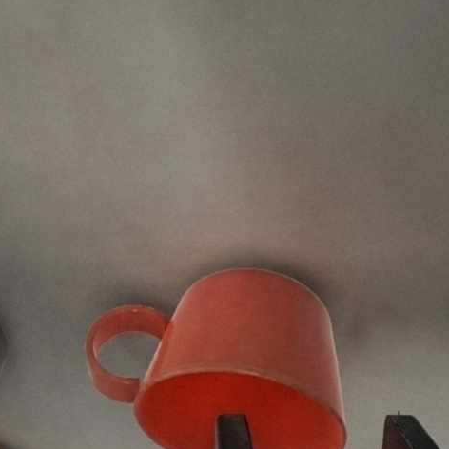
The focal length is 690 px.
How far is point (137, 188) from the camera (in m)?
0.18
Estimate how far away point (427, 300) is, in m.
0.20
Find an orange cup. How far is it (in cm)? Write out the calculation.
Position in the image: (220, 331)
Opposite edges: (107, 397), (336, 360)
Size in pixels = sqrt((336 - 107)^2 + (397 - 360)^2) = 232 px
True size: about 6.5 cm
Distance = focal length * true size / size in pixels = 690 * 6.5 / 232 = 19.3 cm
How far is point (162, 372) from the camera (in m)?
0.17
